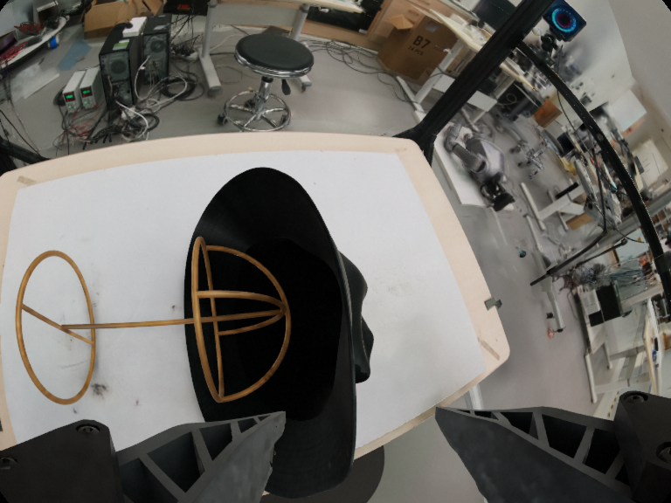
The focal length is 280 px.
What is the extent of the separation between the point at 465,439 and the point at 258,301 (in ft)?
1.080

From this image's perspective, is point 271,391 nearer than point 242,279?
Yes

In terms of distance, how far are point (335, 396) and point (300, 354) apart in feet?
0.563

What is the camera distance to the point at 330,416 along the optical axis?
184 mm

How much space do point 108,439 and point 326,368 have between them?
12.12 inches

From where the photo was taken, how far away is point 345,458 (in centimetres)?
13.7

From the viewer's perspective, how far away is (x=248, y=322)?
0.351 m

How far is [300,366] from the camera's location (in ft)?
1.064

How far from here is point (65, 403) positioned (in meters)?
0.158

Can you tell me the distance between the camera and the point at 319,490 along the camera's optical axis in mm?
137

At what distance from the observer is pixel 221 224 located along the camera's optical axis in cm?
30.6

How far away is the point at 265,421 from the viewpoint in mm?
65

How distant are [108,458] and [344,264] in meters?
0.233

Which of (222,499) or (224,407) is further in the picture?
(224,407)

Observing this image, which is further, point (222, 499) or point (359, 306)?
point (359, 306)

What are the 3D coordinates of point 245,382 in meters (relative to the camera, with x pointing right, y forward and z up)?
(-0.103, 0.293, -0.152)

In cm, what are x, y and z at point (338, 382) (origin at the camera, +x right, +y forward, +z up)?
(0.2, 17.8, -8.9)
